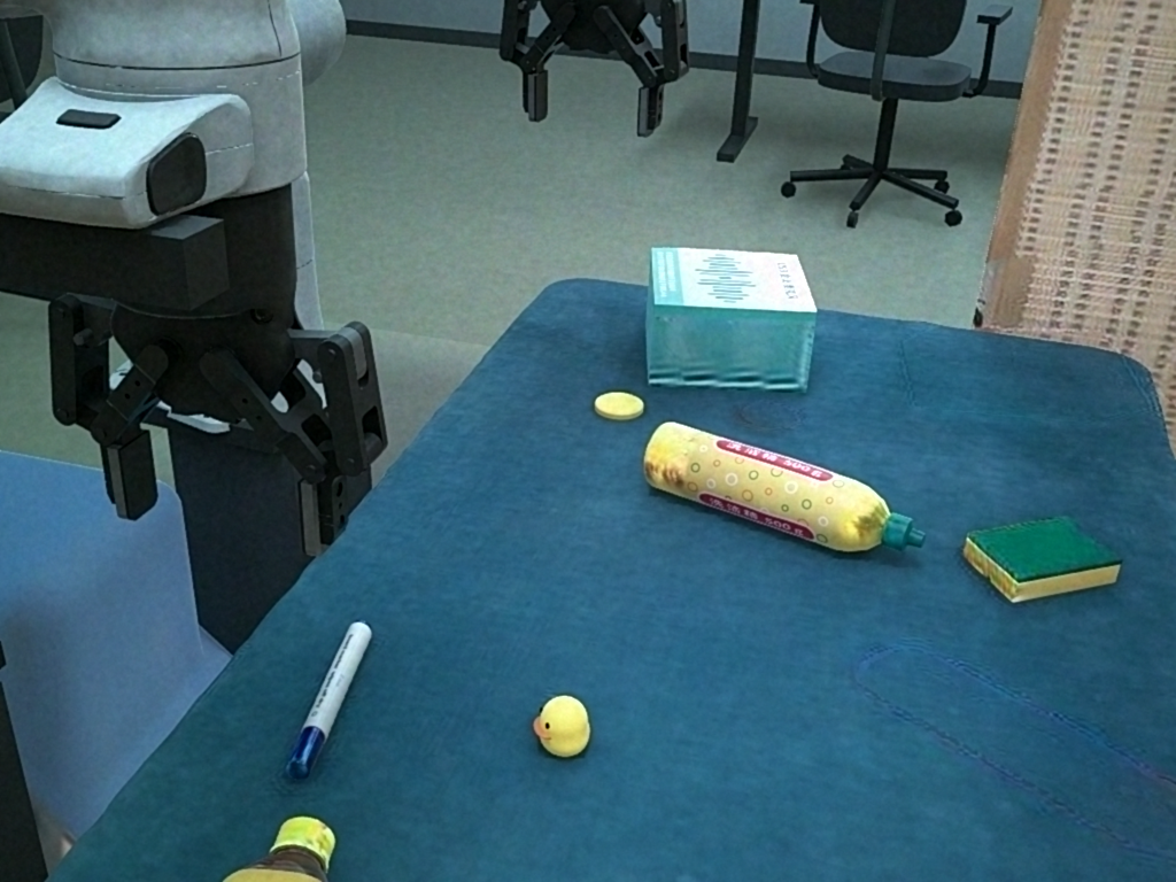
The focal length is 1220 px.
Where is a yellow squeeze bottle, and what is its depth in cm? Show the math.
Position in the image: (828, 500)
Opposite edges: (754, 521), (777, 455)
Apparent size = sqrt((777 - 754)^2 + (521 - 455)^2) = 70 px
True size: about 5.9 cm
Distance = focal length * true size / apparent size = 1220 * 5.9 / 70 = 102.8 cm
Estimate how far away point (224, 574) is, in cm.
123.8
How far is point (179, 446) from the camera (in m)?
1.181
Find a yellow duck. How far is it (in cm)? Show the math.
Position in the image: (572, 719)
Opposite edges: (549, 701), (579, 752)
Apparent size = sqrt((579 - 549)^2 + (752 - 701)^2) = 59 px
True size: about 3.7 cm
Distance = focal length * true size / apparent size = 1220 * 3.7 / 59 = 76.5 cm
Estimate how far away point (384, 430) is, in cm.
51.6
